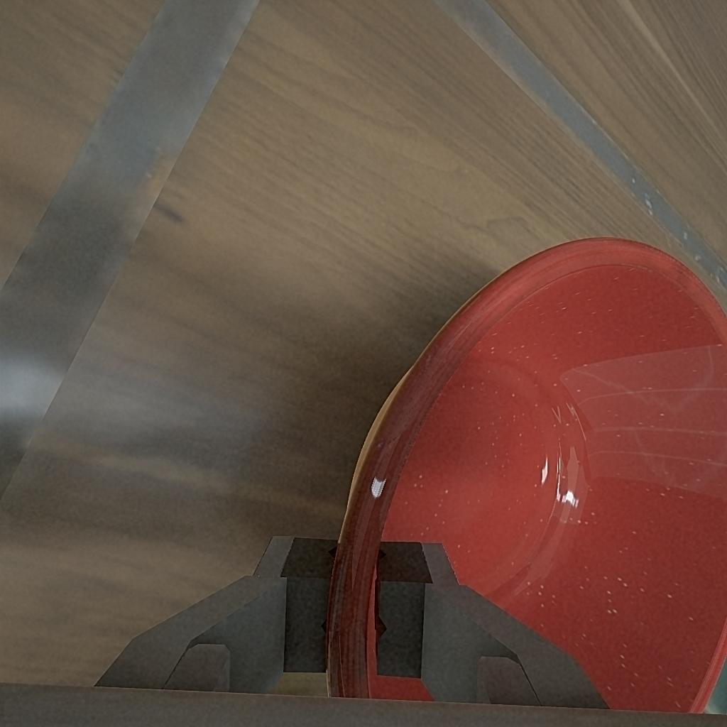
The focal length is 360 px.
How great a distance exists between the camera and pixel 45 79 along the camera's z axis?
0.355 feet

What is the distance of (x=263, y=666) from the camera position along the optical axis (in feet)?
0.199

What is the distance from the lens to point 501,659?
0.047 metres

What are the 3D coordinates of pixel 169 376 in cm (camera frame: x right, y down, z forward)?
(-6.7, 0.5, 12.4)

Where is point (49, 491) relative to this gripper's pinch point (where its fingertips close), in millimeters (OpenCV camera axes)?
(-96, -8, 27)

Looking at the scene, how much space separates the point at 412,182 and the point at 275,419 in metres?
0.122

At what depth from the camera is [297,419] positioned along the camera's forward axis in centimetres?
14.4

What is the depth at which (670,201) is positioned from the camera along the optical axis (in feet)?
0.845

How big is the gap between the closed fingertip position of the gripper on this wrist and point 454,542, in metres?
0.076

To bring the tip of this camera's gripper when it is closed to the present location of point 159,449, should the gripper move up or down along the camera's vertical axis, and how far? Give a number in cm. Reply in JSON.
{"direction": "up", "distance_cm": 1.8}

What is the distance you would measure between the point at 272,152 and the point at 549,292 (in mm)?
112

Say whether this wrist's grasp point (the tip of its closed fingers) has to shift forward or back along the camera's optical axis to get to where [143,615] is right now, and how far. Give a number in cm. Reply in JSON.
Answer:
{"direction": "forward", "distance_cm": 3.9}

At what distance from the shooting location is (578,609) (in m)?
0.146

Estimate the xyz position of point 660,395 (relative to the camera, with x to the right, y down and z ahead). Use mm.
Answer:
(115, 12, 138)

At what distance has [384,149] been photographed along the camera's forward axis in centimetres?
15.8

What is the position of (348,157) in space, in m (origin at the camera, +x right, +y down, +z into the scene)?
(-0.006, -0.087, 0.151)

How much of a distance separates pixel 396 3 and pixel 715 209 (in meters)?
0.297

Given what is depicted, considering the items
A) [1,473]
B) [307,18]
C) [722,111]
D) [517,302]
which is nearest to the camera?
[517,302]

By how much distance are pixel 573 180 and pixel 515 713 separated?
252 millimetres

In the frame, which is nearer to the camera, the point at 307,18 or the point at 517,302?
the point at 517,302

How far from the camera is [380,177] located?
0.517 feet

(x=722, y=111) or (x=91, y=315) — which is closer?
(x=91, y=315)

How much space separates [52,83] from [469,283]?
170 millimetres

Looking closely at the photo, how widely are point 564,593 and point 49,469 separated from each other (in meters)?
0.197

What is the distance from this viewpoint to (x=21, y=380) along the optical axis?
108 mm

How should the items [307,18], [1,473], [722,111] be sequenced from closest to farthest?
1. [1,473]
2. [307,18]
3. [722,111]

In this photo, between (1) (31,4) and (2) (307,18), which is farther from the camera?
(2) (307,18)
